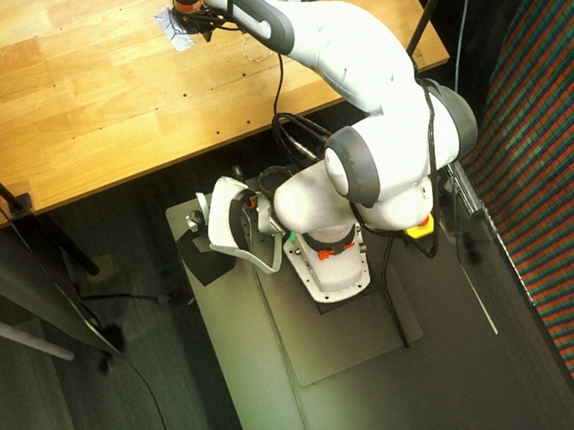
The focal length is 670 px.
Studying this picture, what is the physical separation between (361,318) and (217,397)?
94.0 cm

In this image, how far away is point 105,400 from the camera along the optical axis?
2274 millimetres

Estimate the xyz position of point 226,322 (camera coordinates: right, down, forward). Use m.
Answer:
(-0.138, 0.247, 1.537)

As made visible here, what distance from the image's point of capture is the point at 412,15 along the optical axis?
5.874 feet

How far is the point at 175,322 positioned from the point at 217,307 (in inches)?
34.14

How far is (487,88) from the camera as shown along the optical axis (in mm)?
1908

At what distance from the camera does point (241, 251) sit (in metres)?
1.427

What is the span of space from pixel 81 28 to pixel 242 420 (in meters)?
1.055

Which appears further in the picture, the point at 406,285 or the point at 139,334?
the point at 139,334

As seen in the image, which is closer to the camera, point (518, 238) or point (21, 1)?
point (21, 1)

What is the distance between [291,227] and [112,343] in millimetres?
1348

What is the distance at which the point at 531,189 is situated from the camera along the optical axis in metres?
2.052

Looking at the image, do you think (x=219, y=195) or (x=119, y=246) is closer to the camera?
(x=219, y=195)

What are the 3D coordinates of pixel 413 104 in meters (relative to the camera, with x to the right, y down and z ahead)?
(0.169, -0.148, 0.896)

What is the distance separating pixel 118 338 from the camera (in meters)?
2.338

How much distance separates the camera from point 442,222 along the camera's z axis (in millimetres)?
2531

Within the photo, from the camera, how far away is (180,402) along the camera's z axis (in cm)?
228.5
